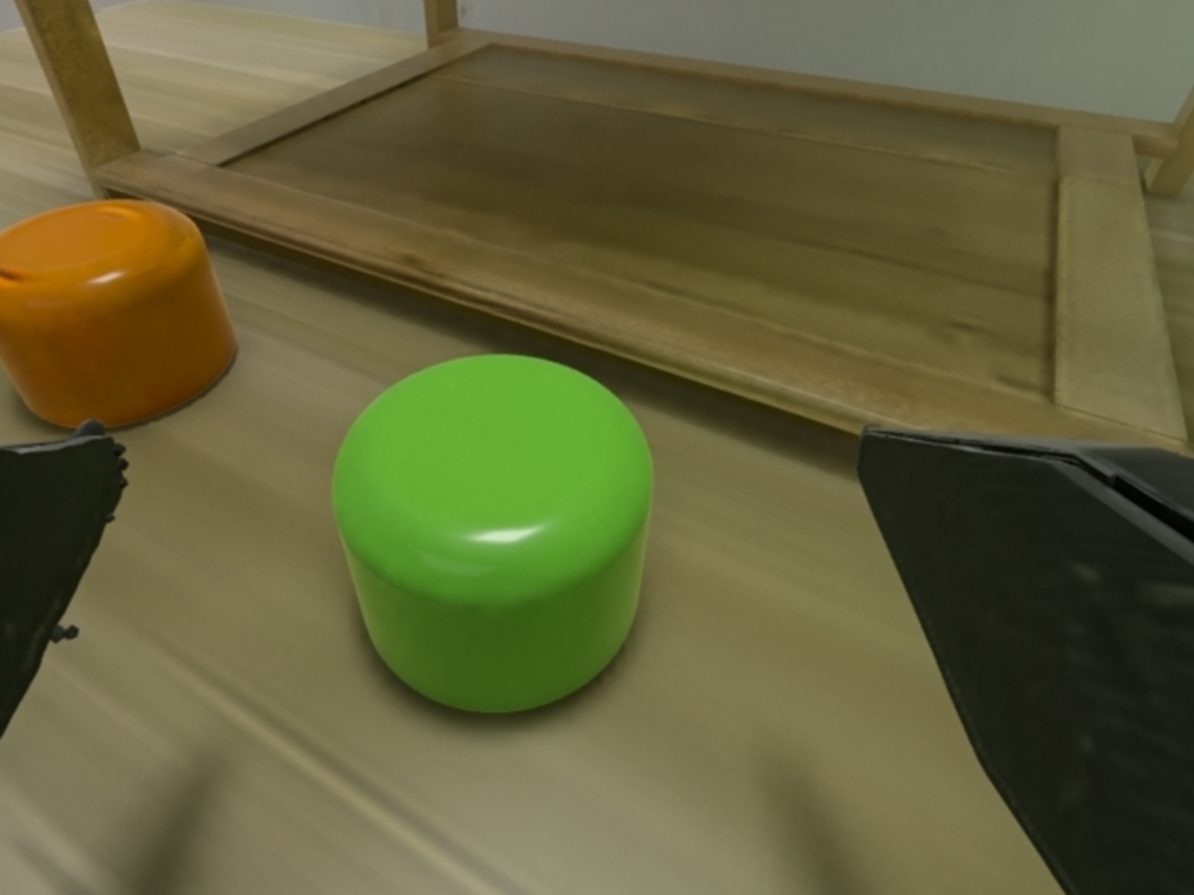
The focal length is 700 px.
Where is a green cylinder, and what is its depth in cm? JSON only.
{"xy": [531, 677], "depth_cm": 10.7}
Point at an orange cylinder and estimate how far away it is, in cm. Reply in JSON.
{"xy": [68, 381], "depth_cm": 15.8}
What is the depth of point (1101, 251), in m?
0.190
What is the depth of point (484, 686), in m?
0.107
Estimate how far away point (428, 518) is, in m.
0.097
